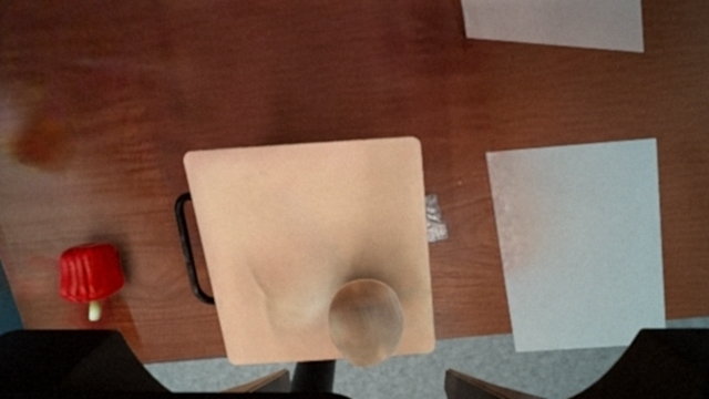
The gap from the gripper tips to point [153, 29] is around 34 cm.
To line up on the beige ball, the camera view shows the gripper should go up.
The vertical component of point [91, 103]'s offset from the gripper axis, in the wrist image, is 12 cm up.
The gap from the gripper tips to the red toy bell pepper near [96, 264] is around 29 cm.
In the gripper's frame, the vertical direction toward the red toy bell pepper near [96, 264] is down.
